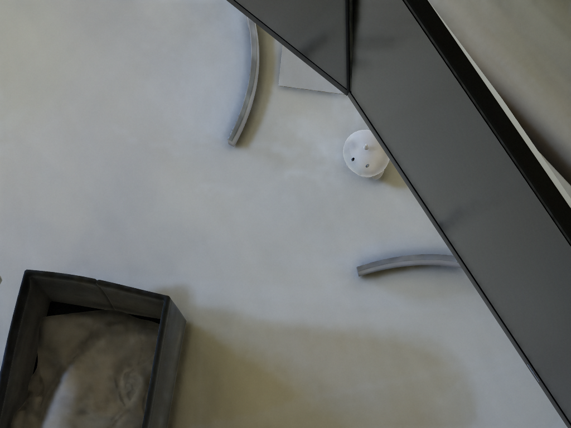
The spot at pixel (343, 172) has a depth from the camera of 1.8 m.
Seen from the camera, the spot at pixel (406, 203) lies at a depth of 1.8 m.
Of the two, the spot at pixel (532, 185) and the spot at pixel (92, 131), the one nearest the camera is the spot at pixel (532, 185).
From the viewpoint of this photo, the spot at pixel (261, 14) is 1.6 m away.
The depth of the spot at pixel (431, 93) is 1.3 m.
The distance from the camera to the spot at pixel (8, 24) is 1.9 m.
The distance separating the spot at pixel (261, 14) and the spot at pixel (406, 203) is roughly 0.3 m.
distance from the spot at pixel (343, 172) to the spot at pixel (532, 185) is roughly 0.6 m
